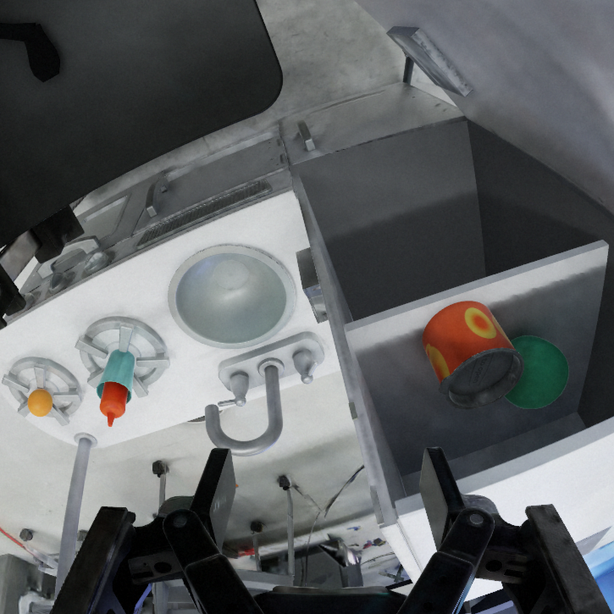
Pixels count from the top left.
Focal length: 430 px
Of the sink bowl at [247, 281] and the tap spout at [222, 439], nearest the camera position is the tap spout.
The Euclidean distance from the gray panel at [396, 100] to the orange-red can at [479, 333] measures 20.4in.
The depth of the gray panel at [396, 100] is 26.0in.
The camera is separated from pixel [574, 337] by 14.4in.
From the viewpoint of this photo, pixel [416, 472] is 18.7in away.
